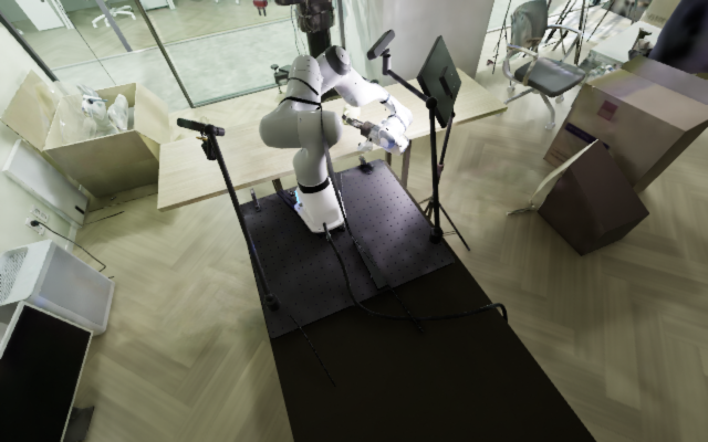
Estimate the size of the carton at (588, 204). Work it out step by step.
Actual size ≈ 58.4 cm
Endpoints: (560, 165), (616, 241)
Size in the image = √((616 − 560)² + (241 − 165)²) = 94 px
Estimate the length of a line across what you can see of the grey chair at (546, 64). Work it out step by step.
Actual size ≈ 64.9 cm
Endpoints: (509, 43), (578, 82)
Size in the image = √((578 − 509)² + (82 − 43)²) = 79 px
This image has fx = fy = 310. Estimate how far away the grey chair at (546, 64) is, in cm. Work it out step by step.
Distance = focal length × actual size / size in the image = 310 × 64.9 / 79 = 254.7 cm
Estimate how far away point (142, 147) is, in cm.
229.2
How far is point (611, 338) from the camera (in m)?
1.631
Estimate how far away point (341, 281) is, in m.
1.042
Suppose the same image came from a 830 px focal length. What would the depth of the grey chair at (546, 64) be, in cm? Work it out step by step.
Distance = focal length × actual size / size in the image = 830 × 64.9 / 79 = 681.9 cm
